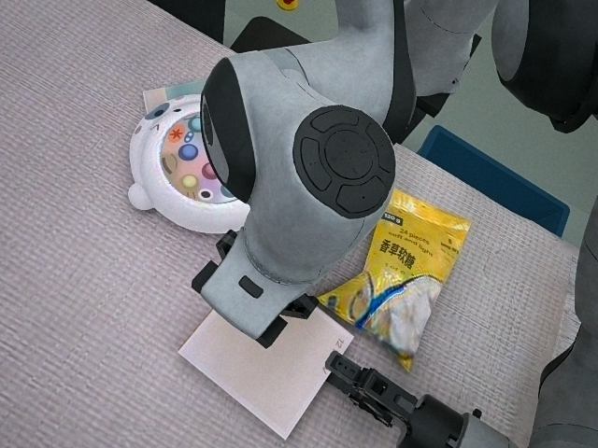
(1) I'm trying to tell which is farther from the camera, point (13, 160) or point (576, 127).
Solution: Point (13, 160)
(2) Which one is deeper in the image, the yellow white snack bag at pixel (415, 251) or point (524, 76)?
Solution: The yellow white snack bag at pixel (415, 251)
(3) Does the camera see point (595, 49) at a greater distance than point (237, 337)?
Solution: No
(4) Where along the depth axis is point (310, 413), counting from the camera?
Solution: 0.589 m
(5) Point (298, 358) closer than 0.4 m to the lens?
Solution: No
